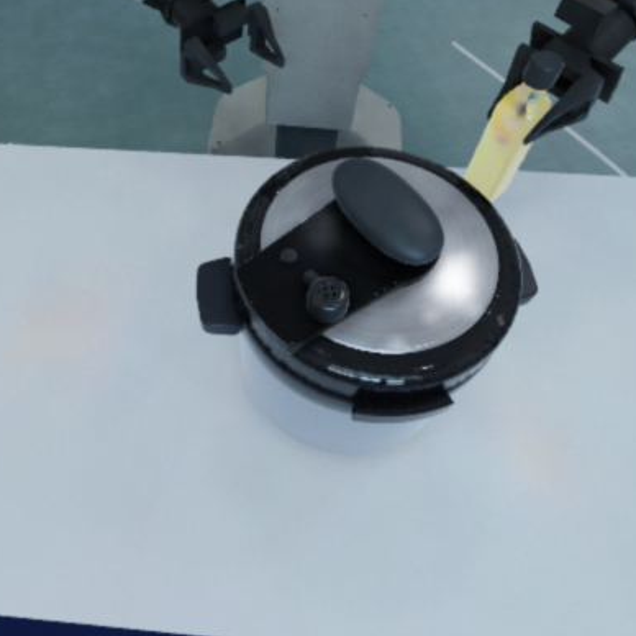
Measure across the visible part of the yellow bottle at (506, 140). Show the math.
Real size ≈ 5.6 cm
Endpoints: (485, 129), (527, 151)
Size in the image = √((527 - 485)² + (151 - 129)²) = 47 px
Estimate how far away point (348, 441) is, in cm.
58.4
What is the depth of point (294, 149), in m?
1.189
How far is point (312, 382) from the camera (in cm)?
47.7
